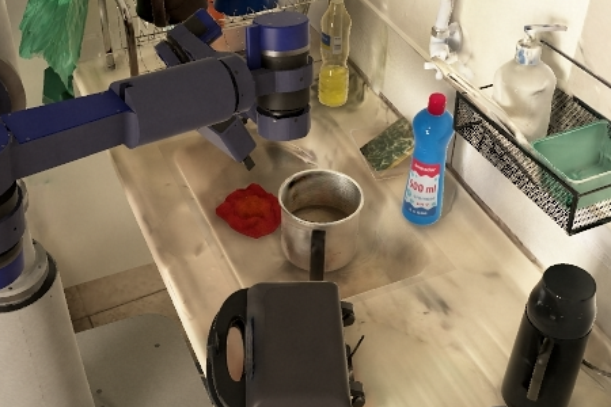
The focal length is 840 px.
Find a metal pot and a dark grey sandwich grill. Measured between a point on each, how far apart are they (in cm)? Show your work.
Metal pot: at (312, 193), depth ~ 156.8 cm
Dark grey sandwich grill: at (279, 383), depth ~ 110.5 cm
Gap across the image ~ 24.0 cm
Depth gap = 156.8 - 110.5 = 46.3 cm
Distance = sqrt(gap across the image**2 + depth gap**2) = sqrt(24.0**2 + 46.3**2) = 52.2 cm
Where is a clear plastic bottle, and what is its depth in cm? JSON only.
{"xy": [331, 97], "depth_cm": 171.8}
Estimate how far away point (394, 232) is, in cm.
149.2
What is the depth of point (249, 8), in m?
1.715
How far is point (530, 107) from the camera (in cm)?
112.8
